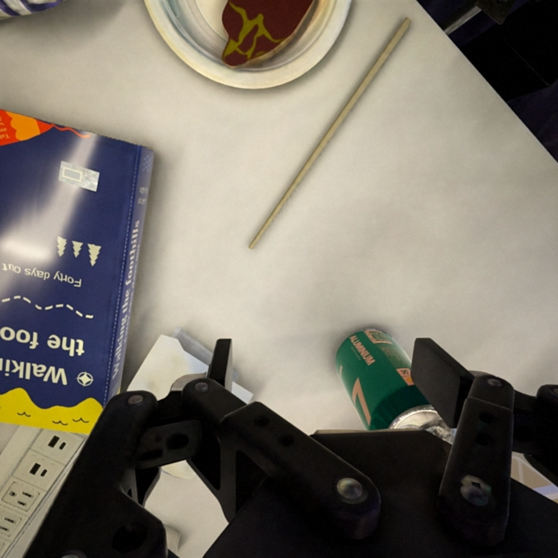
range delta the wooden stick at pixel 301,175 minus the spot at 128,407 ... 0.19 m
the spot at 520,399 depth ... 0.12 m
sensor-to-spot at 161,541 distance ... 0.06 m
distance from camera to the spot at 327,22 ... 0.26 m
the spot at 99,223 distance from viewpoint ... 0.25 m
the spot at 459,382 depth (from camera) ... 0.12 m
the spot at 241,24 depth (from camera) ... 0.25 m
